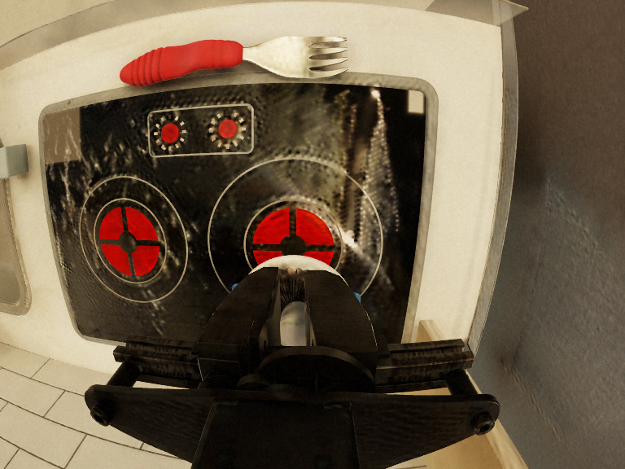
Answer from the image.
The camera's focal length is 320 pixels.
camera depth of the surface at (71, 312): 0.213 m
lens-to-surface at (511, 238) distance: 0.353 m
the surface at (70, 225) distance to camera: 0.192 m
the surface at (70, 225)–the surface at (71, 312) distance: 0.078 m
